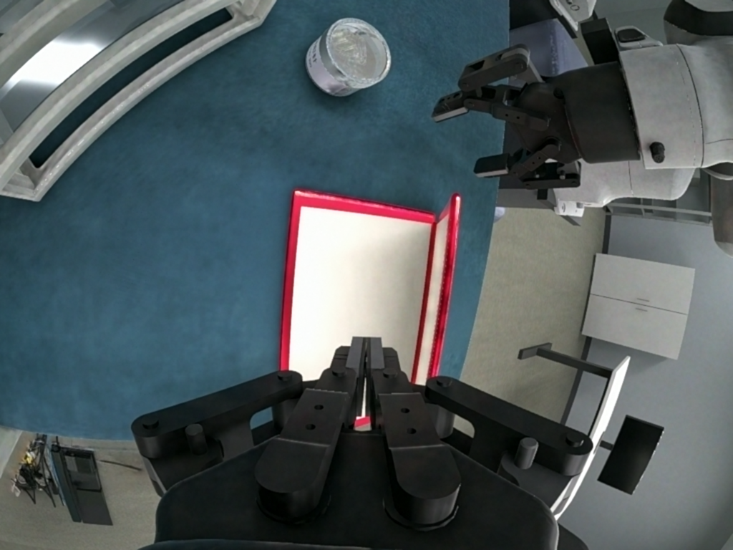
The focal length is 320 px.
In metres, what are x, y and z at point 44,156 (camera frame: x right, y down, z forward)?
(-0.209, -0.077, 0.125)

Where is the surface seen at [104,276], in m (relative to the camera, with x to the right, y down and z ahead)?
(-0.174, 0.001, 0.165)

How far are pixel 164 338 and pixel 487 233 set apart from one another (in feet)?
1.208

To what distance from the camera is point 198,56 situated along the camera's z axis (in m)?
0.169

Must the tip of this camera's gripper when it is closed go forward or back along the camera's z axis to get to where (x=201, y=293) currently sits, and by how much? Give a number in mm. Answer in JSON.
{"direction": "forward", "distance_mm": 62}

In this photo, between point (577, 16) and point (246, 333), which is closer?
point (246, 333)

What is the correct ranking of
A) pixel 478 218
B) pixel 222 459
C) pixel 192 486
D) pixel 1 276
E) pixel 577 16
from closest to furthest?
pixel 192 486 → pixel 222 459 → pixel 1 276 → pixel 478 218 → pixel 577 16

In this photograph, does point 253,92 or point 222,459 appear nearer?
point 222,459

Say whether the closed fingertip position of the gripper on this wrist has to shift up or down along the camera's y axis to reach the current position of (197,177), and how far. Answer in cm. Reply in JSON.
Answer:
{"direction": "up", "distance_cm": 10.7}

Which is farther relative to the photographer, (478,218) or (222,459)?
(478,218)

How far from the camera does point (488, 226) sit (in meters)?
0.389

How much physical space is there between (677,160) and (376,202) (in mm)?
242

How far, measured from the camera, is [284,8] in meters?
0.199

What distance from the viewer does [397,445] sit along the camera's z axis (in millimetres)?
64

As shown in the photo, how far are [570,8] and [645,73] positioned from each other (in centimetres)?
68.8

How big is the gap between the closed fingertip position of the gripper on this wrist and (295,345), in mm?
120

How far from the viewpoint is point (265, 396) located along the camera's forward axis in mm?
90

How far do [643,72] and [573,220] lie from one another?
1.586 feet

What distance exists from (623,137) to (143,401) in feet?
1.254

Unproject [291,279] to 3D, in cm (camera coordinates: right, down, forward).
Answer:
(-5.7, 0.4, 24.2)

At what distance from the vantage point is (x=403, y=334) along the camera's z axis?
0.320 metres

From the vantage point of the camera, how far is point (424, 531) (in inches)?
1.78

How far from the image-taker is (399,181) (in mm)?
295

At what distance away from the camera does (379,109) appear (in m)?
0.269

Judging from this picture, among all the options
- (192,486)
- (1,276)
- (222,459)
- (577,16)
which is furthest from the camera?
(577,16)

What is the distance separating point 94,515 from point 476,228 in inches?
59.29

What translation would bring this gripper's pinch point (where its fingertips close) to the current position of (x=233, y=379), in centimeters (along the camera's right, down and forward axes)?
(-10.4, 4.2, 8.4)
